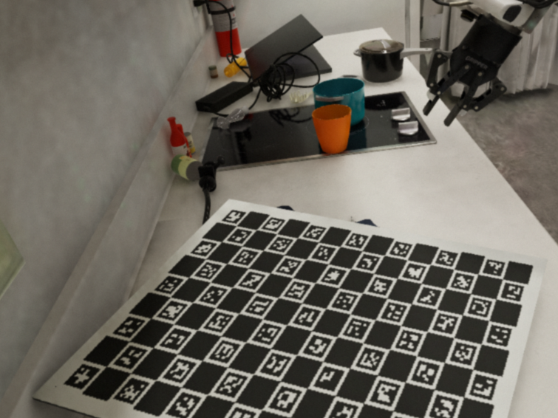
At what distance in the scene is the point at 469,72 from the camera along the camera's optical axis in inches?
30.84

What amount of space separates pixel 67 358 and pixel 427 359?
38.5 centimetres

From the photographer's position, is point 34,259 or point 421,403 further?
point 34,259

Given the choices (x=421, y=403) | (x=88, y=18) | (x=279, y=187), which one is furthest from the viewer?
(x=279, y=187)

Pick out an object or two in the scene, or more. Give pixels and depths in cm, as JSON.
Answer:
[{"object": "black pot", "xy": [388, 72], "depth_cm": 125.1}, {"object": "orange cup", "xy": [325, 117], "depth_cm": 98.1}, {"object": "calibration board", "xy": [270, 346], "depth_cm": 48.2}, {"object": "black power adapter", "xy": [218, 100], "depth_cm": 126.6}]

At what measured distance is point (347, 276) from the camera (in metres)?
0.549

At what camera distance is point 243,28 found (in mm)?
1838

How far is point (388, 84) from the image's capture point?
1.263 meters

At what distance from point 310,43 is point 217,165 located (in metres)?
0.633

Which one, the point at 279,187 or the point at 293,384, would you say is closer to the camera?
the point at 293,384

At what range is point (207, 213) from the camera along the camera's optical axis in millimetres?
819

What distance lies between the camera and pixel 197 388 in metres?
0.448

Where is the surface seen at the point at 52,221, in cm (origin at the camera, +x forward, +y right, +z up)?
(55.4, -26.7, -1.5)

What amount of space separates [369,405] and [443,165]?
1.816ft

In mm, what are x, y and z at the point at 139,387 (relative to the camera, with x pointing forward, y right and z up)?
(449, -135, -173)

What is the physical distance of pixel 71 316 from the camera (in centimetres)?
53.3

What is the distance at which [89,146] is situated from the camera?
67.4 centimetres

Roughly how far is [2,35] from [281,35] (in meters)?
1.193
